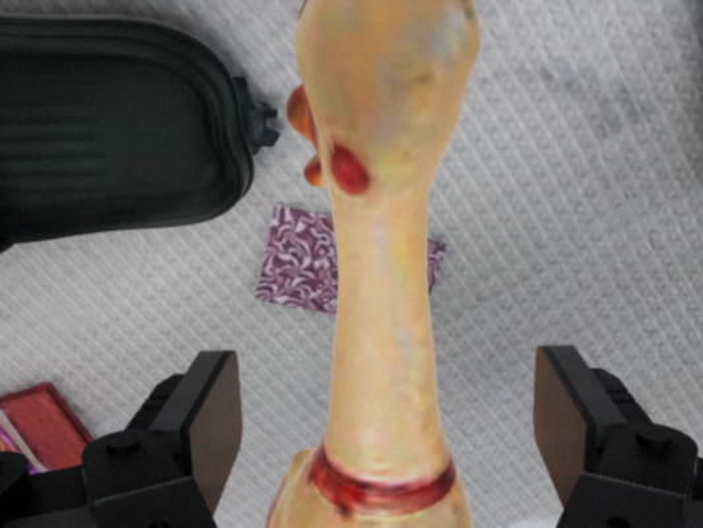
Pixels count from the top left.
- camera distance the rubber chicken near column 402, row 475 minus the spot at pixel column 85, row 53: -8.2 cm
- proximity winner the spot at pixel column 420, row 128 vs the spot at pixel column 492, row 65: the spot at pixel column 420, row 128
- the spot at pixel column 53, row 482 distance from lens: 11.1 cm
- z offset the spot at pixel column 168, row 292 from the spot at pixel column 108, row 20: 9.3 cm
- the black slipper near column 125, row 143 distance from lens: 32.2 cm
